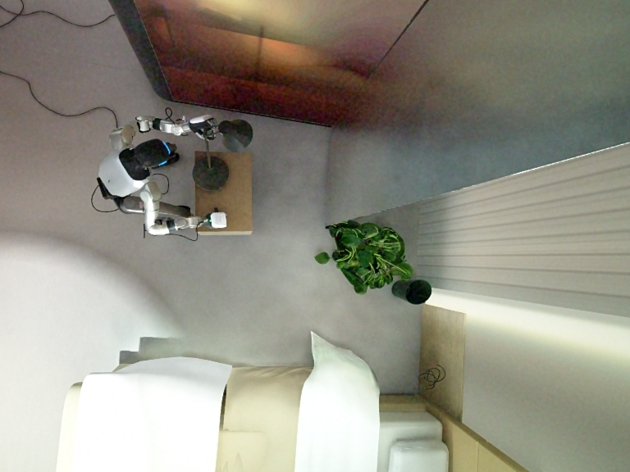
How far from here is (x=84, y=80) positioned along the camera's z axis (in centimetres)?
245.2

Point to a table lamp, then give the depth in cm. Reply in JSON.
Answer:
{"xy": [205, 171], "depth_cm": 210.3}

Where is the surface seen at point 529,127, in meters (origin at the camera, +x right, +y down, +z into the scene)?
(0.487, -0.247, 0.833)

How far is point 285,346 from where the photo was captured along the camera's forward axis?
2630 millimetres

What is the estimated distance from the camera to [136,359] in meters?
2.421

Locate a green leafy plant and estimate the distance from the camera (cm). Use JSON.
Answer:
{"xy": [367, 259], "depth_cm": 241.2}

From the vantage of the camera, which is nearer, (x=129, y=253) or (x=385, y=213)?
(x=129, y=253)

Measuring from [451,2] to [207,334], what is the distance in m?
2.289

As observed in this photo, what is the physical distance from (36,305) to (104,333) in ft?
1.455

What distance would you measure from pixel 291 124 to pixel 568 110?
218.8cm

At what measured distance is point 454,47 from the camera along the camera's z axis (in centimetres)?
117.1

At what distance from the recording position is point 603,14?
0.680 metres

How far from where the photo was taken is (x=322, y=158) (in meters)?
2.770

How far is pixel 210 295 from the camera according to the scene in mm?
2542

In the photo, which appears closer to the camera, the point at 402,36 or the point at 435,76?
the point at 435,76

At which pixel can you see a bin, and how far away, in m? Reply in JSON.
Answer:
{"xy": [414, 287], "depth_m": 2.786}

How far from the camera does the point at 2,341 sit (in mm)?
2267

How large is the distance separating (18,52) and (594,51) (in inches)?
121.70

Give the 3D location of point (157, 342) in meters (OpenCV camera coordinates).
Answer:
(-1.056, 0.716, 2.453)

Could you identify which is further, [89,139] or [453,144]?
[89,139]
